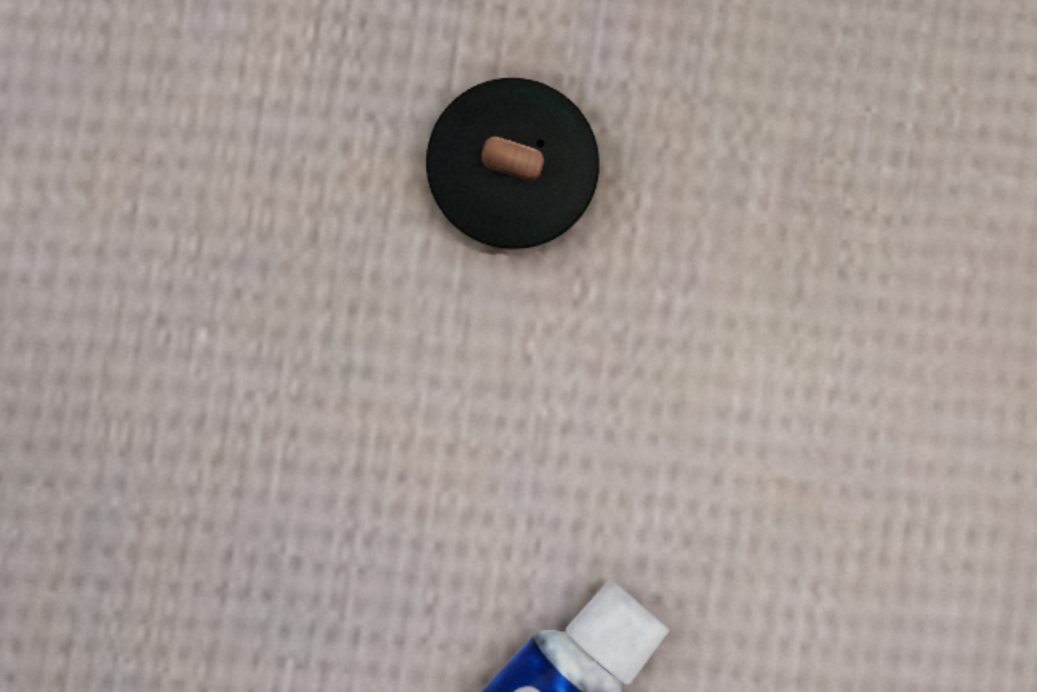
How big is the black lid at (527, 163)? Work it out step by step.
Real size ≈ 6.1 cm
Endpoints: (426, 163), (599, 163)
Apparent size = 599 - 426 = 173 px
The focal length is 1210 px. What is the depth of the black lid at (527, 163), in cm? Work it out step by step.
Distance from the camera = focal length · real size / apparent size = 1210 · 6.1 / 173 = 42.7 cm
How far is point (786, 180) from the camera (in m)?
0.455
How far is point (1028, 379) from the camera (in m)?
0.461
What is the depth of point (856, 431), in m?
0.454
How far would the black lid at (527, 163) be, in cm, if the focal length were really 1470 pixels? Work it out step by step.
Distance from the camera = focal length · real size / apparent size = 1470 · 6.1 / 173 = 51.8 cm
